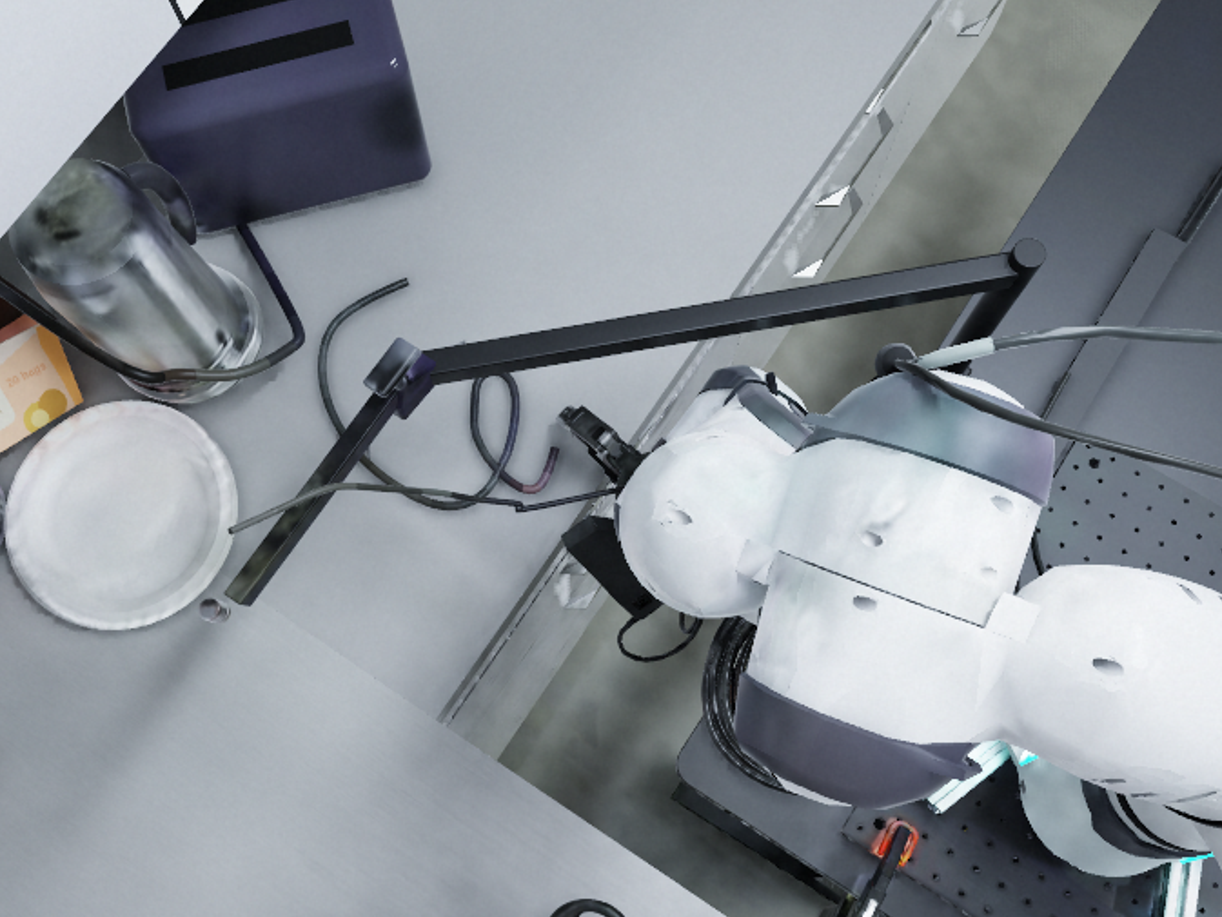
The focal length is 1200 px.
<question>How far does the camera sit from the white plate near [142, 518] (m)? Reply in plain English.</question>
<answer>Estimated at 1.22 m.</answer>
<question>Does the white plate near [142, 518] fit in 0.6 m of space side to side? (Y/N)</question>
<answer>Y</answer>
